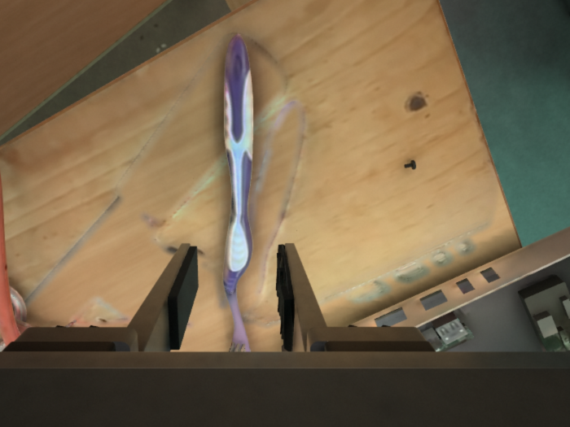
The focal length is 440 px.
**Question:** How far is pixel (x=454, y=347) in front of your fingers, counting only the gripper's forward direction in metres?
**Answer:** 0.049 metres forward.

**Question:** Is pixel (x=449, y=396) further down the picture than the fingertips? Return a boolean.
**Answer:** True.

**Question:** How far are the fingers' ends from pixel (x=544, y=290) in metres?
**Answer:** It measures 0.163 metres.

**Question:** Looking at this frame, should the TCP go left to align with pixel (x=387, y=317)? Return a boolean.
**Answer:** false

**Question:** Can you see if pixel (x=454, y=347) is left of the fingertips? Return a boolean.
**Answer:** false

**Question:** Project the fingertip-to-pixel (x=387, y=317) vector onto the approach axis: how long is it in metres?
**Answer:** Something like 0.044 metres.

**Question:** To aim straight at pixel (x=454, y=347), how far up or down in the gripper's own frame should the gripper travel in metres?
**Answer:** That's 0.070 metres down, gripper frame.

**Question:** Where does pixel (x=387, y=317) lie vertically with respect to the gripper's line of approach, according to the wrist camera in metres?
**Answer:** Moving 0.049 metres down aligns it.

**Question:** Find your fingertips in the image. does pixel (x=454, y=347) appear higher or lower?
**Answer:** Pixel (x=454, y=347) is lower in the image.

